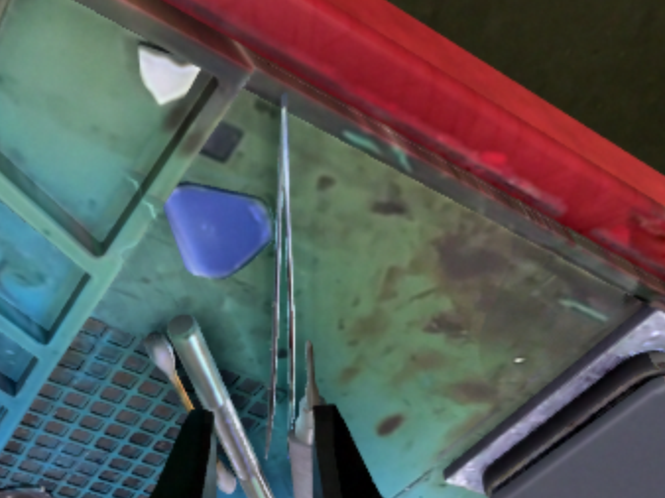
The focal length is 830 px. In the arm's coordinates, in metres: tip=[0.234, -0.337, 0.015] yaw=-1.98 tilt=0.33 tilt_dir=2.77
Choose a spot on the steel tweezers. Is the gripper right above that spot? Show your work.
Steel tweezers: pixel (290, 266)
Going straight down, the gripper lands at: (264, 277)
Offset right in the picture ~ 0.006 m
Offset up in the picture ~ 0.012 m
Picture right, in the arm's axes = (cos(yaw), sin(yaw)) = (cos(-1.98), sin(-1.98)) = (-0.398, -0.917)
Picture up, in the arm's axes = (-sin(yaw), cos(yaw)) = (0.917, -0.398)
Move = offset right * picture right + offset up * picture up = 0.006 * (-0.398, -0.917) + 0.012 * (0.917, -0.398) = (0.009, -0.010) m
Goal = tip + move = (0.234, -0.337) + (0.009, -0.010) = (0.243, -0.347) m
Length of the move = sqrt(0.009**2 + (-0.010)**2) = 0.013 m
Lined up (within 0.02 m)? 0.013 < 0.02, so yes
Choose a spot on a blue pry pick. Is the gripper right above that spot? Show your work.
Blue pry pick: pixel (203, 223)
Going straight down, the gripper lands at: (264, 277)
Offset right in the picture ~ -0.015 m
Offset up in the picture ~ 0.019 m
Picture right, in the arm's axes = (cos(yaw), sin(yaw)) = (cos(-1.98), sin(-1.98)) = (-0.398, -0.917)
Picture up, in the arm's axes = (-sin(yaw), cos(yaw)) = (0.917, -0.398)
Move = offset right * picture right + offset up * picture up = -0.015 * (-0.398, -0.917) + 0.019 * (0.917, -0.398) = (0.023, 0.006) m
Goal = tip + move = (0.234, -0.337) + (0.023, 0.006) = (0.257, -0.331) m
Length of the move = sqrt(0.023**2 + 0.006**2) = 0.024 m
Lined up (within 0.02 m)? 0.024 >= 0.02, so no
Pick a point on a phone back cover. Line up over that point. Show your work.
Phone back cover: pixel (638, 497)
Going straight down, the gripper lands at: (264, 277)
Offset right in the picture ~ 0.112 m
Offset up in the picture ~ -0.076 m
Picture right, in the arm's axes = (cos(yaw), sin(yaw)) = (cos(-1.98), sin(-1.98)) = (-0.398, -0.917)
Picture up, in the arm's axes = (-sin(yaw), cos(yaw)) = (0.917, -0.398)
Move = offset right * picture right + offset up * picture up = 0.112 * (-0.398, -0.917) + (-0.076) * (0.917, -0.398) = (-0.114, -0.072) m
Goal = tip + move = (0.234, -0.337) + (-0.114, -0.072) = (0.120, -0.409) m
Length of the move = sqrt((-0.114)**2 + (-0.072)**2) = 0.135 m
Lined up to begin with (within 0.02 m)? 0.135 >= 0.02, so no
